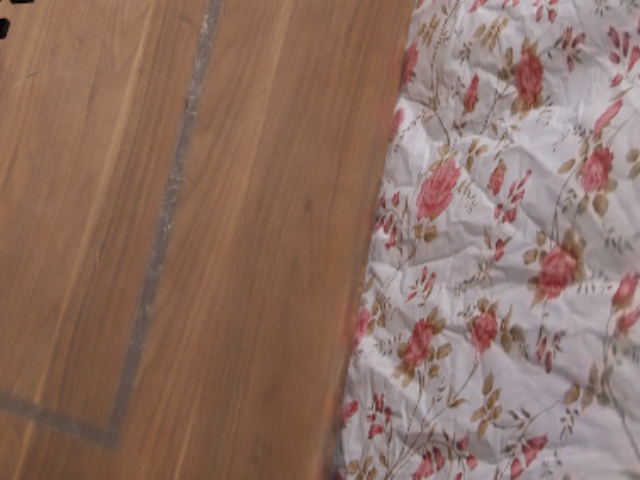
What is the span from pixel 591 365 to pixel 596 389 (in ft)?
0.082

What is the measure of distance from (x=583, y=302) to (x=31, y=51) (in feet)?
2.324

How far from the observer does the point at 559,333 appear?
5.083 feet

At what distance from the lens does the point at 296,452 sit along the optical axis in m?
1.833

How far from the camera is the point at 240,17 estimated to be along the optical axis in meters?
2.004

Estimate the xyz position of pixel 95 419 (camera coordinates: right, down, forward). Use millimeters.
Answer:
(-240, 193, 1723)

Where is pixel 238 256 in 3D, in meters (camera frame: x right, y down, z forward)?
(-0.095, 0.020, 1.883)

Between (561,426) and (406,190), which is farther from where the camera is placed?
(406,190)

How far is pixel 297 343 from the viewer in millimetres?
1883

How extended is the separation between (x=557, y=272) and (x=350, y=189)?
1.519 feet

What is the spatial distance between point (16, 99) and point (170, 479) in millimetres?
460

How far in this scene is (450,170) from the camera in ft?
6.164

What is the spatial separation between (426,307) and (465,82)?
0.957 feet

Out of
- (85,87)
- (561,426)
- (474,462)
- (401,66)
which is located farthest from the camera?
(401,66)

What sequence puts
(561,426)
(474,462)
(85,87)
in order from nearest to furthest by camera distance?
(561,426), (474,462), (85,87)

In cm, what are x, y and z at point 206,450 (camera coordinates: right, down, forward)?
(-12.5, 23.1, 177.7)

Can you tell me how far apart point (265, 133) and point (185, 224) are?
0.576 feet

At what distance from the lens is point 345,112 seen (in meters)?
2.035

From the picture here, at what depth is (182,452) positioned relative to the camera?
1.762 metres

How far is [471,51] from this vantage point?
191.2 cm

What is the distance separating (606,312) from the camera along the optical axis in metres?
1.496

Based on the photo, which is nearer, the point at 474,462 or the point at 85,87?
the point at 474,462
